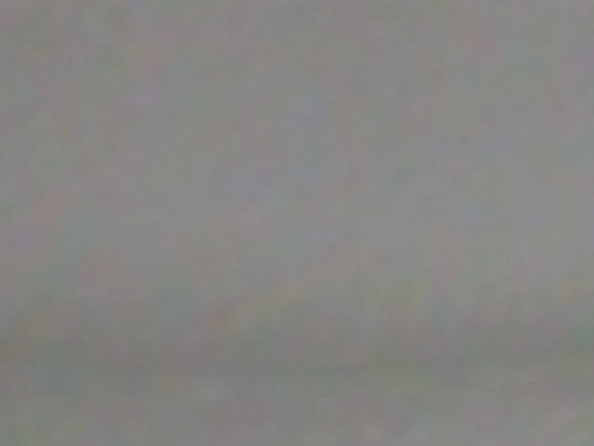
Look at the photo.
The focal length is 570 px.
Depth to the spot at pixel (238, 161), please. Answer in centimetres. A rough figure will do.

About 7 centimetres.

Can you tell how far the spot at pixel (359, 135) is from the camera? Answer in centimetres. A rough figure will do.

About 7 centimetres.

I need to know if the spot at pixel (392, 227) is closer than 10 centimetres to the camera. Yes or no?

Yes.

